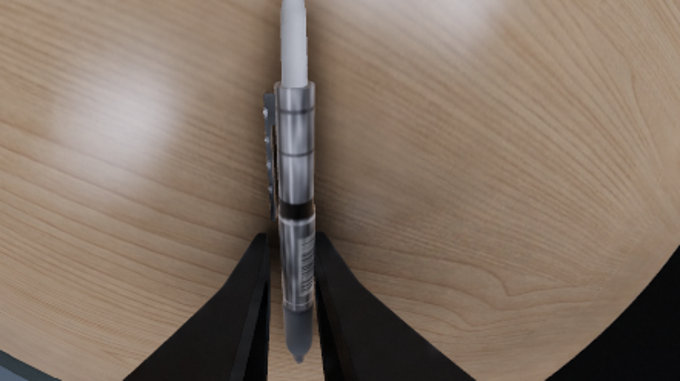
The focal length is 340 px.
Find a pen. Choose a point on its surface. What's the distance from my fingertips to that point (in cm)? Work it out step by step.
Where the fingertips would meet: pixel (290, 245), depth ≈ 10.9 cm
Pen: pixel (286, 96), depth ≈ 7.7 cm
Forward = object depth - fingertip depth = 7.7 - 10.9 = -3.2 cm
Right of the fingertips ≈ 0.0 cm
Down from the fingertips ≈ -4.3 cm
Straight-line distance = sqrt(forward^2 + right^2 + down^2) = sqrt((-3.2)^2 + 0.0^2 + (-4.3)^2) = 5.4 cm
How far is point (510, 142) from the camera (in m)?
0.094
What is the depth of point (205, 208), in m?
0.102
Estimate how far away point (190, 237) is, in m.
0.108
